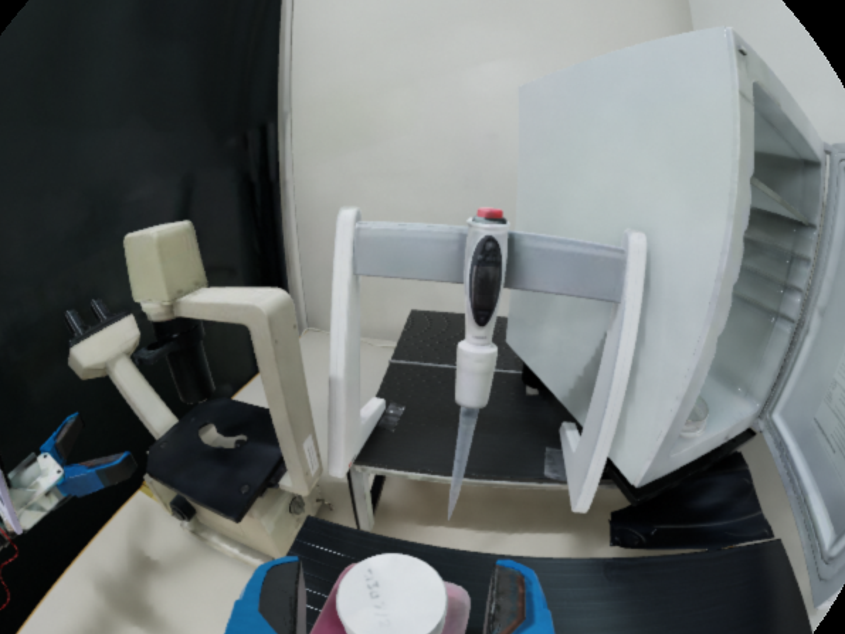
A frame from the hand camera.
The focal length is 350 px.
Relative to where the gripper currently aims, the spot at (600, 220) lies 21.5 centimetres to the right and 23.2 centimetres up.
Only counting the approach direction, the beige microscope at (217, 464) is forward of the fingertip plane by 23.3 centimetres.
For alignment with the beige microscope, the direction of travel is left.
Measured left/right from the fingertips, the spot at (555, 441) sits 20.4 centimetres to the right.
